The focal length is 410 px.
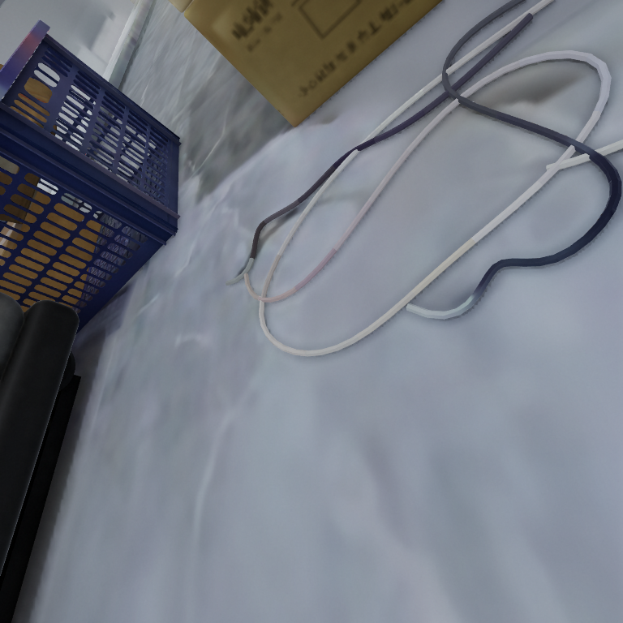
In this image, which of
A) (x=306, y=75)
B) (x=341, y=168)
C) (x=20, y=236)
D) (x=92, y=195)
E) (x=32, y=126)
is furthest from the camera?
(x=20, y=236)

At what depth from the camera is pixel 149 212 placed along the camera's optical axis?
2.055 feet

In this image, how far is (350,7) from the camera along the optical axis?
0.42 meters

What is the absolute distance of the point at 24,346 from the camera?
568 millimetres

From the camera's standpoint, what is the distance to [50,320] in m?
0.60

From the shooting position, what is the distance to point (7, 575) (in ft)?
1.72

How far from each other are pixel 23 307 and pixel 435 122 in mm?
804

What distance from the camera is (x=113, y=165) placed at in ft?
2.06

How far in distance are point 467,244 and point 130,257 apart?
1.939 feet

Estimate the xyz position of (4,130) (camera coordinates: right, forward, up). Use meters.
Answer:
(-0.371, 0.501, 0.219)

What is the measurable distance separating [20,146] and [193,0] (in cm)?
28.8

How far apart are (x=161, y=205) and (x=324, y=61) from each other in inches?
13.20

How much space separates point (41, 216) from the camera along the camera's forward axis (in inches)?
23.47

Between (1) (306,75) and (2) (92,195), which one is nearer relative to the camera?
(1) (306,75)

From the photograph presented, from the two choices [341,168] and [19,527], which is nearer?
[341,168]

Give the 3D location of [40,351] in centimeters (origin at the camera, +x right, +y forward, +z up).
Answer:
(-37.6, 57.5, -5.6)

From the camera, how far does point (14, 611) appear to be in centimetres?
51.8

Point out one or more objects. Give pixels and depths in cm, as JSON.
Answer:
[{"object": "blue plastic crate", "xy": [139, 199], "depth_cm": 62.9}, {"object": "white cord", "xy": [469, 245], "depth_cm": 28.4}]
